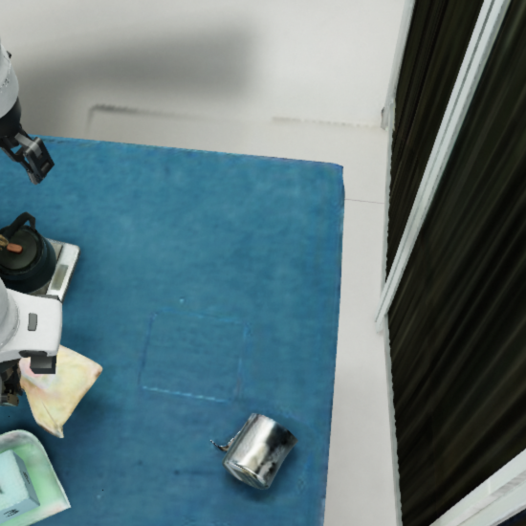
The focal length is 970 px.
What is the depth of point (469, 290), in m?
1.308
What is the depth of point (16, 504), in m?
1.235
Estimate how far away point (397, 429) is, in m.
1.921
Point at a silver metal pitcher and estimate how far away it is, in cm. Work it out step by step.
Pixel: (256, 468)
Opposite edges: (232, 475), (268, 417)
Size in the image = sqrt((268 - 232)^2 + (475 - 417)^2) = 68 px
Actual size ≈ 9.2 cm
Distance from the camera = focal length * actual size / size in the image = 970 * 9.2 / 68 = 131.2 cm
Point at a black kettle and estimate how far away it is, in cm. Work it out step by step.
Pixel: (35, 280)
Opposite edges: (2, 227), (43, 286)
Size in the image = sqrt((43 - 2)^2 + (286 - 227)^2) = 72 px
Actual size ≈ 9.9 cm
Distance from the camera = focal length * actual size / size in the image = 970 * 9.9 / 72 = 133.4 cm
